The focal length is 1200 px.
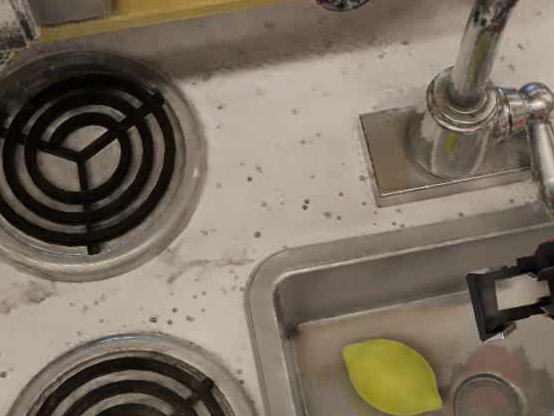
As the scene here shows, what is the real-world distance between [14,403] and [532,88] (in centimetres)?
31.2

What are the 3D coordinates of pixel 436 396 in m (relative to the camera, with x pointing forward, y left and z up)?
(0.669, -0.089, -0.105)

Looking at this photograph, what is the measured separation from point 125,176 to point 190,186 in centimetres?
3.5

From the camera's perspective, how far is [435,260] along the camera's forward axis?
0.67 metres

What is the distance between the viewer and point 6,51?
1.235ft

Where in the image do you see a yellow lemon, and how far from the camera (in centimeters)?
(386, 378), 66.1 centimeters

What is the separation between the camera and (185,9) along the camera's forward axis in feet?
1.41

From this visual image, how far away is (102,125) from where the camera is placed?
2.180 feet

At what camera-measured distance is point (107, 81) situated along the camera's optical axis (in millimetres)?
670

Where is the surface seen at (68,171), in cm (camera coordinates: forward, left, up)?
(66.3, 11.3, 2.0)

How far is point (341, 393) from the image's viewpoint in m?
0.69

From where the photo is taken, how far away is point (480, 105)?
1.981 ft

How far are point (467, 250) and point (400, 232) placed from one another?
41 millimetres

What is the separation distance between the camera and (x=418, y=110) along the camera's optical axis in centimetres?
62.9

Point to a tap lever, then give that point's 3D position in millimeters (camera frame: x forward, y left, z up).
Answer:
[542,101], at (630, -141, 56)

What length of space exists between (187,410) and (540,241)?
0.22 meters
